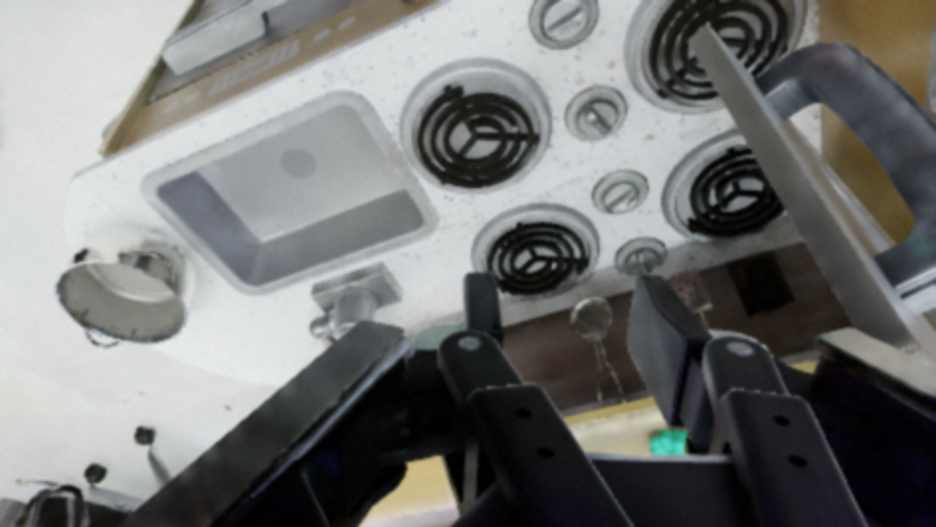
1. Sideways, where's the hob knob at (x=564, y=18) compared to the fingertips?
Right 6 cm.
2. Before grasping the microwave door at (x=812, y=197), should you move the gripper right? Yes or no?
Yes.
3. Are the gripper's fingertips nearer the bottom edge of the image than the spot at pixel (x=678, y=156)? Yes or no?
Yes.
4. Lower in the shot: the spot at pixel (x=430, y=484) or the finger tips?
The spot at pixel (x=430, y=484).
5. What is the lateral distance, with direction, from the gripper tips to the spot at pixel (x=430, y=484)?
Left 4 cm.
